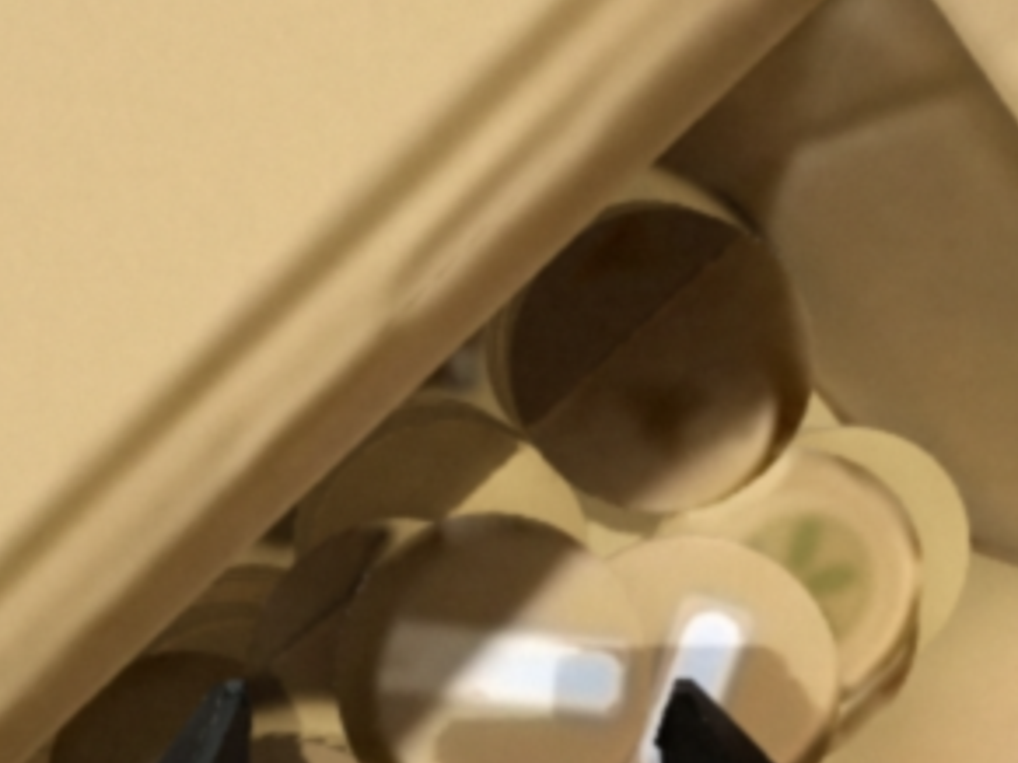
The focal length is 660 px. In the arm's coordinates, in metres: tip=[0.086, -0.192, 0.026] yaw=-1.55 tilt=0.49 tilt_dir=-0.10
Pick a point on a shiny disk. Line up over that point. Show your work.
Shiny disk: at (481, 677)
Spot straight below the gripper: (451, 696)
Offset right in the picture ≈ 0.005 m
Offset up in the picture ≈ 0.003 m
Picture right, in the arm's axes = (cos(yaw), sin(yaw)) = (cos(-1.55), sin(-1.55)) = (0.021, -1.000)
Picture up, in the arm's axes = (-sin(yaw), cos(yaw)) = (1.000, 0.021)
Move = offset right × picture right + offset up × picture up = 0.005 × (0.021, -1.000) + 0.003 × (1.000, 0.021) = (0.003, -0.005) m
Target = tip + move = (0.086, -0.192) + (0.003, -0.005) = (0.089, -0.197) m
Length of the move = √(0.003² + (-0.005)²) = 0.006 m
Lined up before moving (within 0.02 m)? 0.006 < 0.02, so yes
